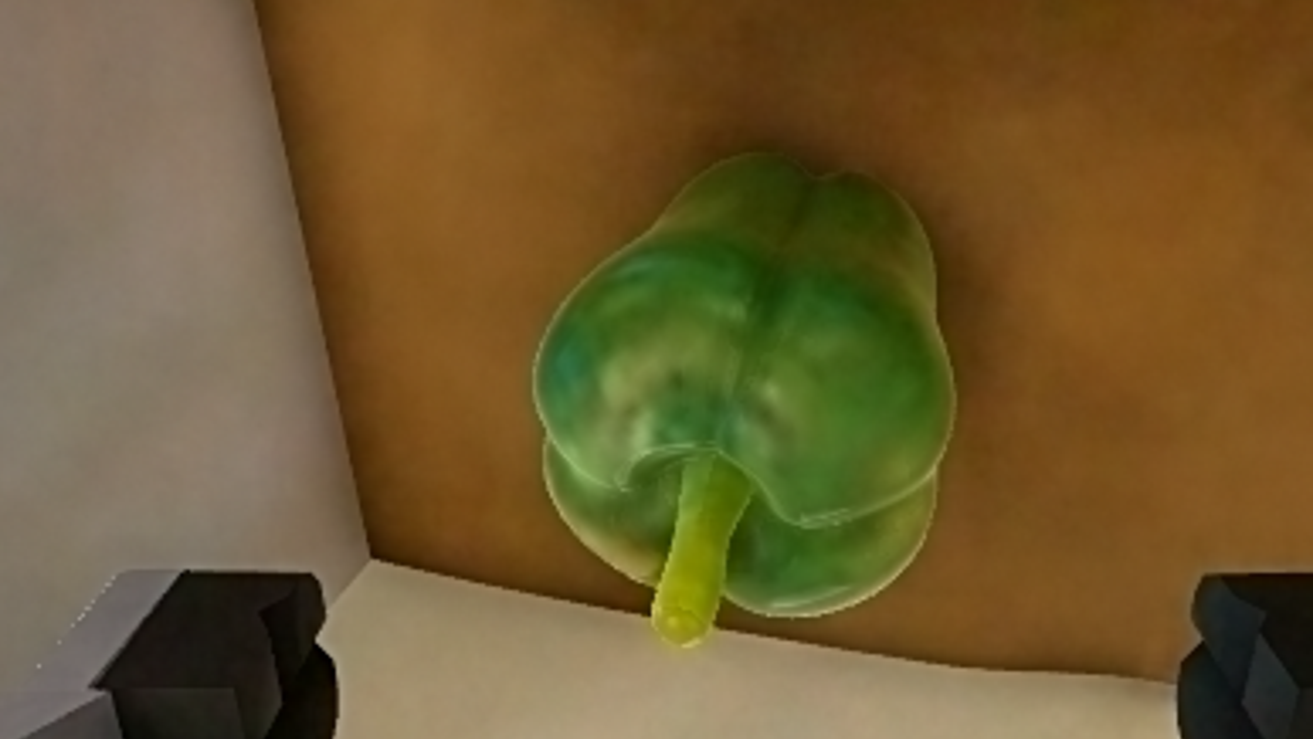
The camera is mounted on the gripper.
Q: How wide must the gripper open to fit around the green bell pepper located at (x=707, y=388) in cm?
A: 4.4 cm
